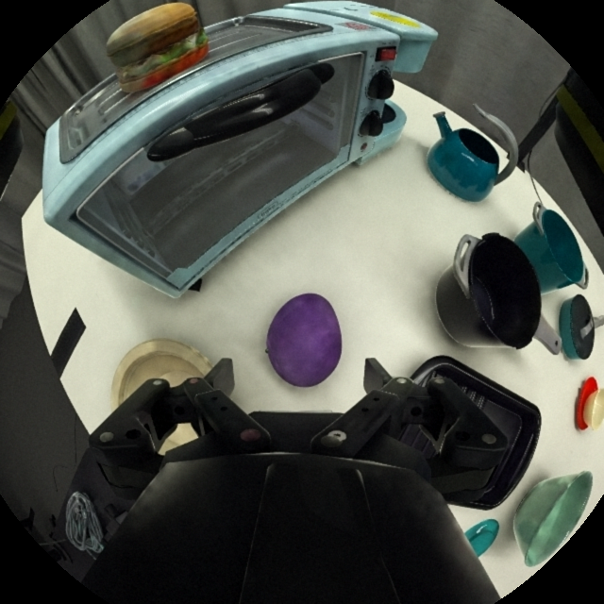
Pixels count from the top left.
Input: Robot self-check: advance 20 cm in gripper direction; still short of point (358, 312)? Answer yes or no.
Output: no
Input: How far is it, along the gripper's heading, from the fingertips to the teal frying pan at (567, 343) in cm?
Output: approx. 5.8 cm
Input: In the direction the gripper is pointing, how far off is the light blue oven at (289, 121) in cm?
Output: approx. 1.3 cm
